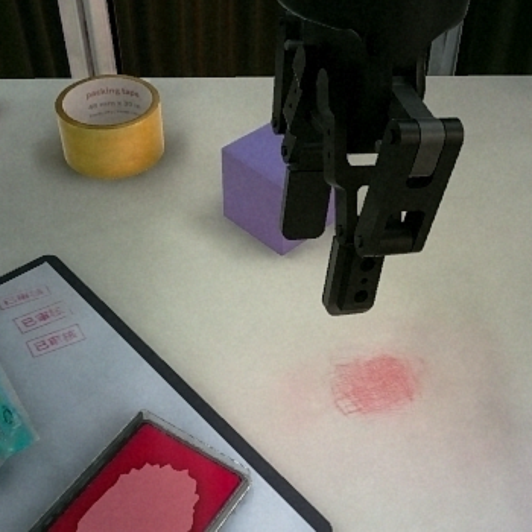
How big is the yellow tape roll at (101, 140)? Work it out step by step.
Real size ~ 8.3 cm
Opposite edges: (60, 133), (161, 119)
Size in pixels = sqrt((161 - 60)**2 + (133 - 119)**2) = 102 px
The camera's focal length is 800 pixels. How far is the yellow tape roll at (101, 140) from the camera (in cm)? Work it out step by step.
Depth = focal length * real size / size in pixels = 800 * 8.3 / 102 = 65.1 cm
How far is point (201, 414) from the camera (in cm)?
49.6
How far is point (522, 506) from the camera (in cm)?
45.9
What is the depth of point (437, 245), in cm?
62.2
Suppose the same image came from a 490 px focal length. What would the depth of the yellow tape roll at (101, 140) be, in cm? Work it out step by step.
Depth = focal length * real size / size in pixels = 490 * 8.3 / 102 = 39.9 cm
